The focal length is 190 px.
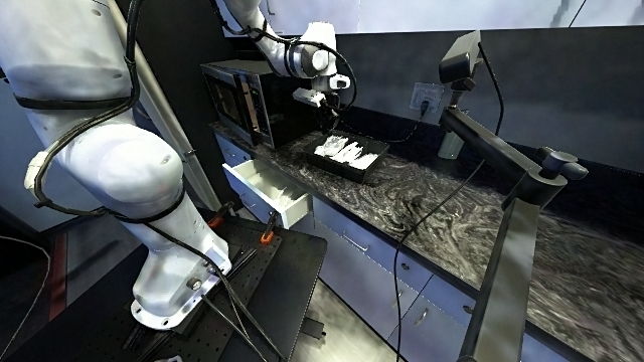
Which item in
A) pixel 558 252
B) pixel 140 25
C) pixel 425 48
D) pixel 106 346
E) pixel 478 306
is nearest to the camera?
pixel 478 306

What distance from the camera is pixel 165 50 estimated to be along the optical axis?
0.99 m

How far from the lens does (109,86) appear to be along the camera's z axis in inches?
10.16

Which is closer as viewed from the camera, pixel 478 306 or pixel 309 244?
pixel 478 306

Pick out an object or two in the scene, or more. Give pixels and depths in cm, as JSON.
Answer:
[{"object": "white utensils", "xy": [327, 151], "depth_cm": 81.6}]

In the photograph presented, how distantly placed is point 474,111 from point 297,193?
0.83 m

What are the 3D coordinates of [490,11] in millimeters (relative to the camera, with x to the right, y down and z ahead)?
(361, -364, 407)

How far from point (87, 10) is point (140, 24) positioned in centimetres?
104.6

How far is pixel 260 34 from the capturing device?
49.1 centimetres

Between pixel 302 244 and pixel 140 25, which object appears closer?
pixel 302 244

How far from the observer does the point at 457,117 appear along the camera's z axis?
30.9cm

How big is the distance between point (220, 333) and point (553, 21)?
0.93 meters

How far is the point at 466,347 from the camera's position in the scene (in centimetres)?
11.7

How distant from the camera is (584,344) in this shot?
0.35 metres

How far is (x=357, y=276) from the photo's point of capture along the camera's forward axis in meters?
0.84

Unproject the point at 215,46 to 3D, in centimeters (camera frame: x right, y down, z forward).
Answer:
(-63.5, -80.3, 113.5)

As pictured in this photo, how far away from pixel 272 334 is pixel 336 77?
72.7cm

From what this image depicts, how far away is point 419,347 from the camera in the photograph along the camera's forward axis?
2.503ft
